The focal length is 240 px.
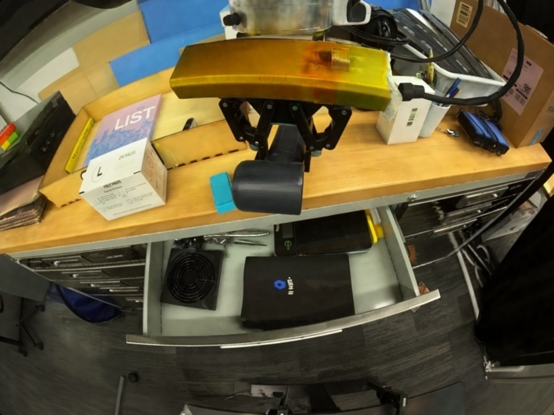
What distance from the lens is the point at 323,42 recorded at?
0.388 feet

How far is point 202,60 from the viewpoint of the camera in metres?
0.124

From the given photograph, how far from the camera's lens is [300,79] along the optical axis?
115 millimetres

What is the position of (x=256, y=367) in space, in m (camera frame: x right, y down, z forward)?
(-0.103, 0.806, 1.006)

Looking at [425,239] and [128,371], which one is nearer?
[425,239]

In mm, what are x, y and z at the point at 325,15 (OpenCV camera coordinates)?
(36, -143, 135)

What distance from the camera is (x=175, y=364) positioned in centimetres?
101.8

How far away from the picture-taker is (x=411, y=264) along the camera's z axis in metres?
0.949

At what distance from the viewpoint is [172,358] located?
1.038 m

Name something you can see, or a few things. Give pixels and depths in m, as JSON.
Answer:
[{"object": "drawer", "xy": [422, 236], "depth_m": 0.611}, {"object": "white printed box", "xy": [114, 195], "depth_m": 0.331}, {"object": "blue block", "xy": [221, 197], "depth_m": 0.352}, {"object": "black case", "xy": [331, 299], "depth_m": 0.391}]

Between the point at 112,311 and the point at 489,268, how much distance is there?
2364 millimetres

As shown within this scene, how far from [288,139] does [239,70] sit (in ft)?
0.566

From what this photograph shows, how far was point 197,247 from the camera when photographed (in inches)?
19.27

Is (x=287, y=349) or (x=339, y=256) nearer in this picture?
(x=339, y=256)

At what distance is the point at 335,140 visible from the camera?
246 millimetres

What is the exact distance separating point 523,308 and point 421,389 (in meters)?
0.674

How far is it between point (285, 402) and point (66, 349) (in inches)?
69.57

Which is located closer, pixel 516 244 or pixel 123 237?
pixel 123 237
